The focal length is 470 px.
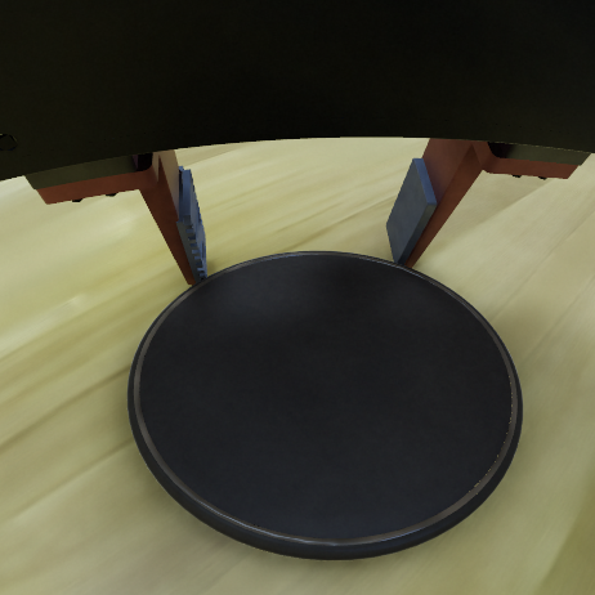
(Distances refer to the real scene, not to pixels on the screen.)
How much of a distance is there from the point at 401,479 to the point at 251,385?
0.147ft

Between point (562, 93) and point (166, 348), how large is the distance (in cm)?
11.6

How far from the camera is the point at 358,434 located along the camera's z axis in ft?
0.353

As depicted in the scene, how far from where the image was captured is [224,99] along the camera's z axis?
0.237 ft

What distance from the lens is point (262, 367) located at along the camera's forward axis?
0.408 feet

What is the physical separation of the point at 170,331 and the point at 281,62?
9.0cm

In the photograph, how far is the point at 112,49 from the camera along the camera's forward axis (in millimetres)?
59

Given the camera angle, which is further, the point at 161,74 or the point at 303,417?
the point at 303,417

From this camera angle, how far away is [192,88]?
6.9cm

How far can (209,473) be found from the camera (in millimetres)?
99

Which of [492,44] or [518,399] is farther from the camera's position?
[518,399]

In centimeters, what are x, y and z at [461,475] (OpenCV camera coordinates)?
(3.8, 4.0, 9.8)

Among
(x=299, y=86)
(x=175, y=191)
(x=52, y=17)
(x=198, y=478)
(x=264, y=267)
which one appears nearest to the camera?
(x=52, y=17)

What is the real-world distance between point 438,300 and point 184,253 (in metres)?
0.081

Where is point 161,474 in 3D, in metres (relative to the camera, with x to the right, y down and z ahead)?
(-0.031, 0.040, 0.098)

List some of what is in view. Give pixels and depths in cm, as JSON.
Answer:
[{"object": "black round coaster", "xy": [358, 435], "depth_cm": 10.7}]

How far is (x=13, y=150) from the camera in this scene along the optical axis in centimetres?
7.2

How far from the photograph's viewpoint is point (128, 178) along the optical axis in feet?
0.298
